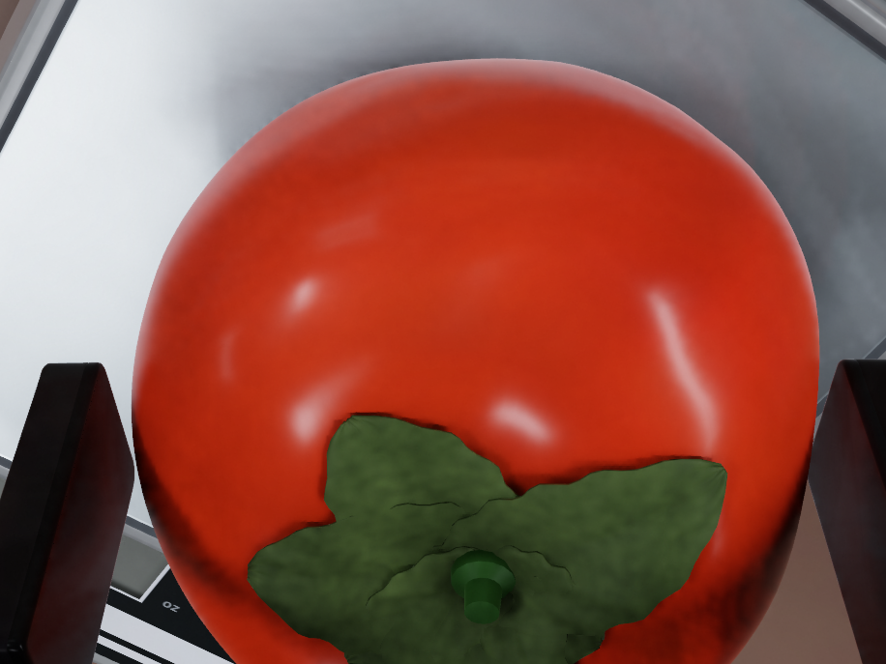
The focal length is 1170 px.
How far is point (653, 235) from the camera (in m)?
0.114
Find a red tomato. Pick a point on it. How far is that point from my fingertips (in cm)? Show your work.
Where the fingertips would meet: at (471, 347), depth ≈ 15.5 cm
Red tomato: at (346, 479), depth ≈ 11.9 cm
Ahead = object depth - fingertip depth = 11.9 - 15.5 = -3.6 cm
Right of the fingertips ≈ -1.4 cm
Down from the fingertips ≈ 1.1 cm
Straight-line distance = √(ahead² + right² + down²) = √((-3.6)² + (-1.4)² + 1.1²) = 4.0 cm
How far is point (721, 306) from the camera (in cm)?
11.6
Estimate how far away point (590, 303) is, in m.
0.114
